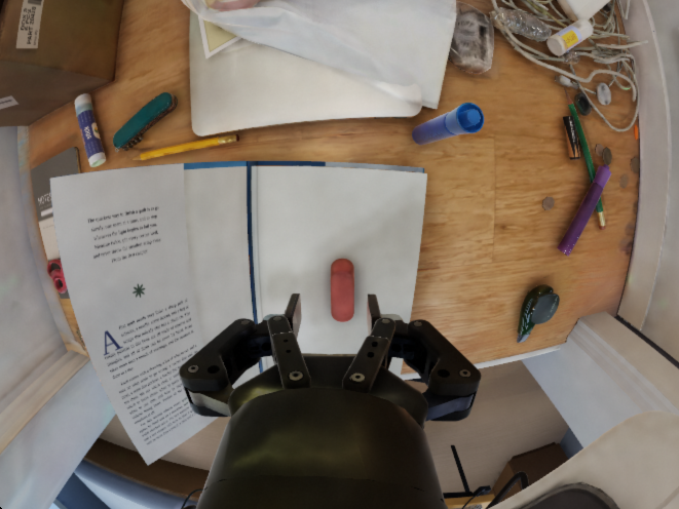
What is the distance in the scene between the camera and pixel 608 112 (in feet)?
0.759

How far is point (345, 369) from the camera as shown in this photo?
5.05 inches

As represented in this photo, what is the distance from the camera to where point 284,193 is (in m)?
0.247

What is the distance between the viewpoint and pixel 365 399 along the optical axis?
0.258ft

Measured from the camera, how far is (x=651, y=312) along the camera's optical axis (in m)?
0.246

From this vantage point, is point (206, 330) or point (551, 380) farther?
point (551, 380)

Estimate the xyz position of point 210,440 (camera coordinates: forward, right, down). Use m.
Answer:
(1.447, -0.786, 1.135)

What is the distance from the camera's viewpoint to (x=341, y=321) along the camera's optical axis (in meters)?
0.271

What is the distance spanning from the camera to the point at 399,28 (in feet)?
0.655

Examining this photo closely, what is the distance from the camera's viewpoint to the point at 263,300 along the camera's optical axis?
10.96 inches

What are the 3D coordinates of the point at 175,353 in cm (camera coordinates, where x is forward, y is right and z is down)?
(19.9, -12.8, 7.8)

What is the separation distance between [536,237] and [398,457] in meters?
0.311

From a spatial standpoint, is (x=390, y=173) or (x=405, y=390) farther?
(x=390, y=173)

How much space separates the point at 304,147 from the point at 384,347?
0.653 ft

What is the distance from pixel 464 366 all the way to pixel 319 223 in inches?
6.74

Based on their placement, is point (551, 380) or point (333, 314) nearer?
point (333, 314)

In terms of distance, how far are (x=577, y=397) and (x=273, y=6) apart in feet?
1.836
